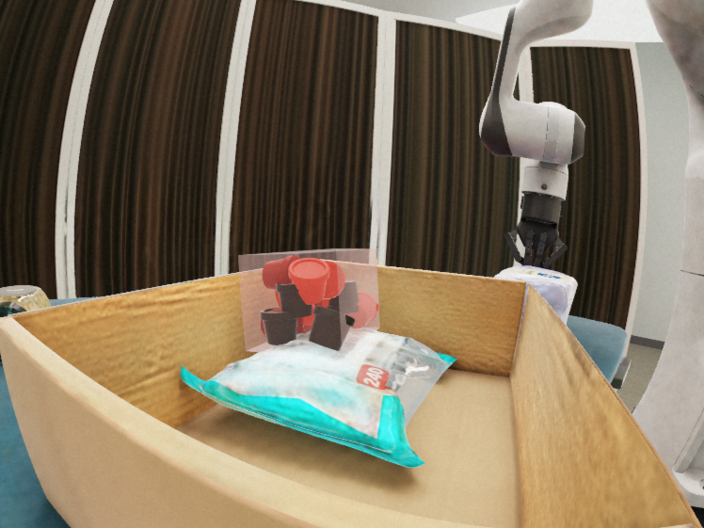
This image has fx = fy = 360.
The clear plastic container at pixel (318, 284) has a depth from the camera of 25.4 cm.
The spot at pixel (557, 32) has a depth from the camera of 39.8 cm.
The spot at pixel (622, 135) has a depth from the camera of 104.1 cm.
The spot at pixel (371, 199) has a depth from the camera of 123.7 cm.
